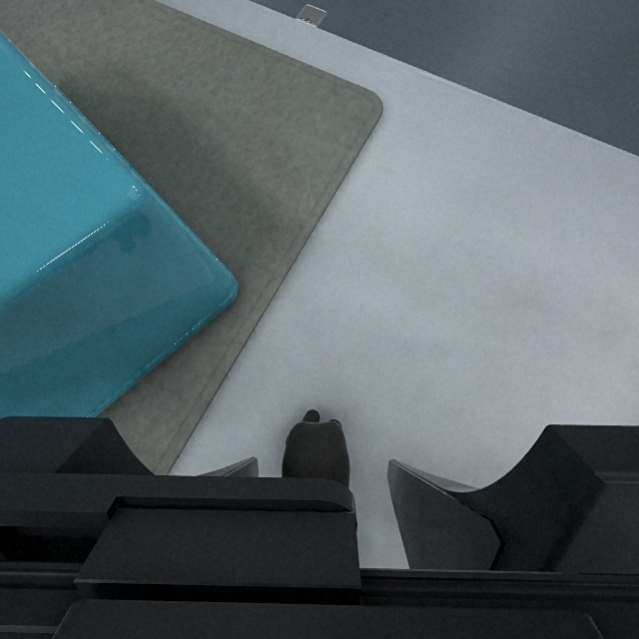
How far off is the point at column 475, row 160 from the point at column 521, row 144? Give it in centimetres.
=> 3.9 centimetres
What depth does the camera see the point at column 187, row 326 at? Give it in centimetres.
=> 18.3 centimetres
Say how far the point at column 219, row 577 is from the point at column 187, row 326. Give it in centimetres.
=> 16.7 centimetres
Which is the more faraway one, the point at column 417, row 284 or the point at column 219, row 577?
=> The point at column 417, row 284
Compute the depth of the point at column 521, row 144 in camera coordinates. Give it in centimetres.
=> 23.7 centimetres
